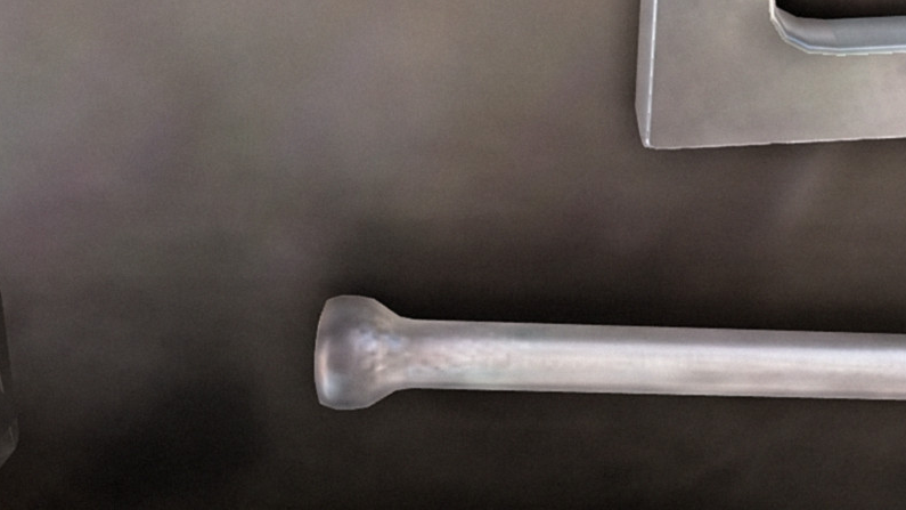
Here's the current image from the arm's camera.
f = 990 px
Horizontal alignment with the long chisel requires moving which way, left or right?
right
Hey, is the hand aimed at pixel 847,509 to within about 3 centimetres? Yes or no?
no
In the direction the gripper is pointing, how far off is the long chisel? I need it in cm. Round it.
4
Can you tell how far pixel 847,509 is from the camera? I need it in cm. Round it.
15
